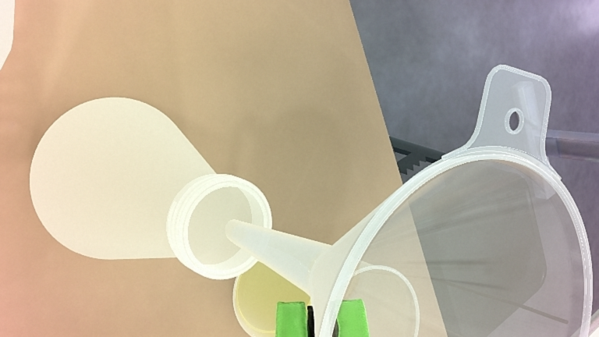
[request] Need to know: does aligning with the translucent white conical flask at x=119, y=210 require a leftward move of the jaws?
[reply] Yes.
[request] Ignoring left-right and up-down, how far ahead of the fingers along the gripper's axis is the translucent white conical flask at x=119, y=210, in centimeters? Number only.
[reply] 14.9
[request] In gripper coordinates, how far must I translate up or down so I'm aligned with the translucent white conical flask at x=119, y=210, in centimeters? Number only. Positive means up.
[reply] -4.1
